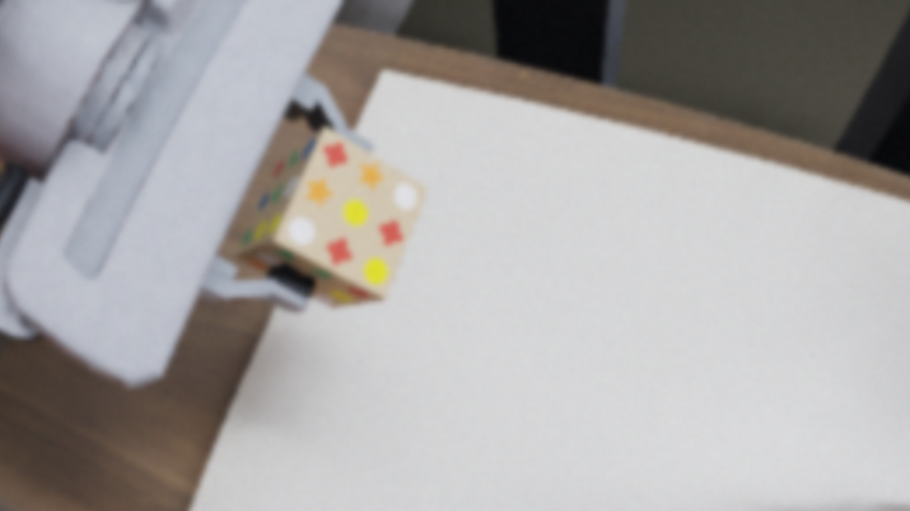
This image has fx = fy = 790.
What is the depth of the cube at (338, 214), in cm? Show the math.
Physical span ≈ 5.7 cm
Endpoints: (309, 275), (369, 154)
Span in pixels = √((369 - 309)² + (275 - 154)²) = 135 px
Depth = focal length × physical span / span in pixels = 790 × 5.7 / 135 = 33.4 cm
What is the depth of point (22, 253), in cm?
25.7
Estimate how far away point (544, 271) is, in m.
0.533
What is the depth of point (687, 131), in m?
0.584
